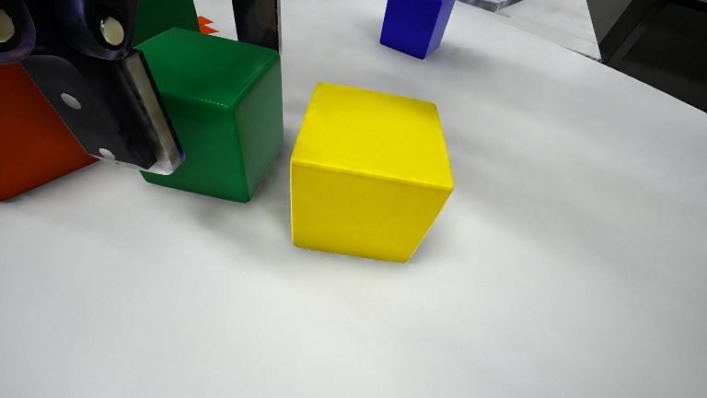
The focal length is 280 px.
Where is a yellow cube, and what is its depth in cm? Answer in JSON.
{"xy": [372, 140], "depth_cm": 9.0}
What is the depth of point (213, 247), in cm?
11.1
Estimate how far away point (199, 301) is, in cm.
9.7
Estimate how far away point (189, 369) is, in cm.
8.4
